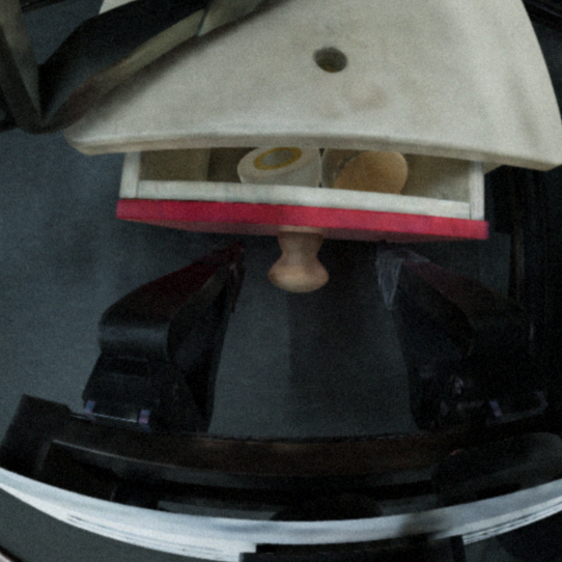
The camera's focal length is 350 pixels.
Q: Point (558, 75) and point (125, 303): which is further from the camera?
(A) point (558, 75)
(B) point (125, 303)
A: (A) point (558, 75)
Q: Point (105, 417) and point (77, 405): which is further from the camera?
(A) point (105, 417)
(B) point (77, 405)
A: (B) point (77, 405)
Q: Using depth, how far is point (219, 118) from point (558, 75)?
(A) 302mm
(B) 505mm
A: (A) 302mm
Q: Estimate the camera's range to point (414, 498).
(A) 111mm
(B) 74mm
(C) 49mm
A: (B) 74mm
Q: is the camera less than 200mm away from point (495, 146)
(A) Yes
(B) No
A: (A) Yes
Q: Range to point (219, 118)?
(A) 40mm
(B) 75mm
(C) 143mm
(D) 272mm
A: (B) 75mm
